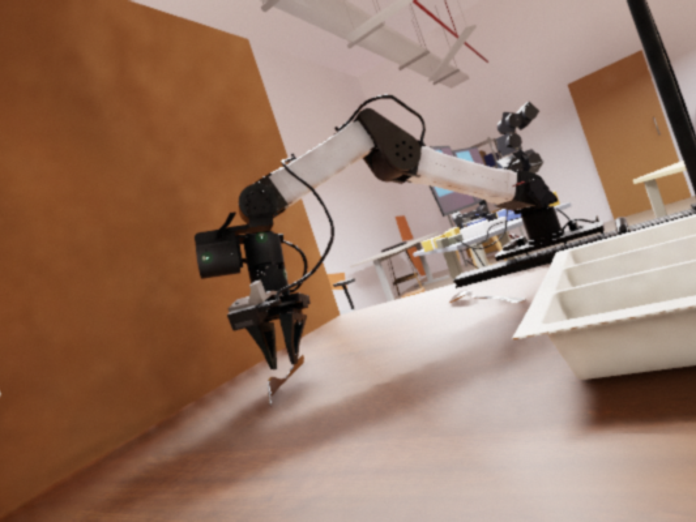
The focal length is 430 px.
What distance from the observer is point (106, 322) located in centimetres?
68.2

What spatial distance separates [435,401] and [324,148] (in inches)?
18.10

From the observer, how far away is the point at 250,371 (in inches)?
33.41

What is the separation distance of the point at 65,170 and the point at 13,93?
0.406 ft

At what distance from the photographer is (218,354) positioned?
0.83m

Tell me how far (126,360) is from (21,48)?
50.6cm

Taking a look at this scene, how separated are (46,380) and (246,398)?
0.27 metres

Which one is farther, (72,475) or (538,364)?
(72,475)

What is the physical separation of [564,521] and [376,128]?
24.03 inches

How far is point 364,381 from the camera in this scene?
513 millimetres

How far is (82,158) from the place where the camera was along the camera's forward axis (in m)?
0.72

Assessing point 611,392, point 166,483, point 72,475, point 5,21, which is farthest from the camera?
point 5,21

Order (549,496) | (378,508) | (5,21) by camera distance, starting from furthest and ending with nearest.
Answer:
(5,21)
(378,508)
(549,496)

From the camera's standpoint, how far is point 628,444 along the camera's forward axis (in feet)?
0.75

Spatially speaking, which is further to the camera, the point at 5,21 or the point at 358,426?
the point at 5,21

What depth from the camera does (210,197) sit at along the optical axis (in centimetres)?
90.9

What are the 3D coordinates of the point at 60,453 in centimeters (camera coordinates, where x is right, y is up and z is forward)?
(-38.4, -25.8, 59.4)

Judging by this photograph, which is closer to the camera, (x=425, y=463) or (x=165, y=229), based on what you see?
(x=425, y=463)

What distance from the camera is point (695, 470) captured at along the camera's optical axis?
194mm

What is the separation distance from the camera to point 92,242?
0.69 metres

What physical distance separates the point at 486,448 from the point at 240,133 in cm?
92.6

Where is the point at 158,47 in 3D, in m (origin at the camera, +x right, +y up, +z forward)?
(-0.385, 0.436, 0.895)

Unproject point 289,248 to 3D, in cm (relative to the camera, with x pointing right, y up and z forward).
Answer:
(-14.3, 3.1, 106.6)
